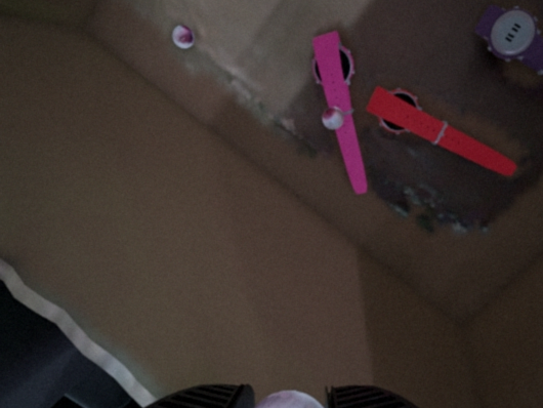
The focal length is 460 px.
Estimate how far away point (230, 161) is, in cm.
41.8
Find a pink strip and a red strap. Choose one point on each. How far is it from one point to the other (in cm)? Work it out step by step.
Pink strip: at (328, 47), depth ≈ 38.6 cm
Red strap: at (386, 107), depth ≈ 39.0 cm
Offset across the image ≈ 6.9 cm
Depth offset = 39.0 - 38.6 = 0.4 cm
Distance = √(offset across the image² + depth offset²) = √(6.9² + 0.4²) = 6.9 cm
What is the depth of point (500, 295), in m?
0.454
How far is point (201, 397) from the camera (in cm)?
8.8
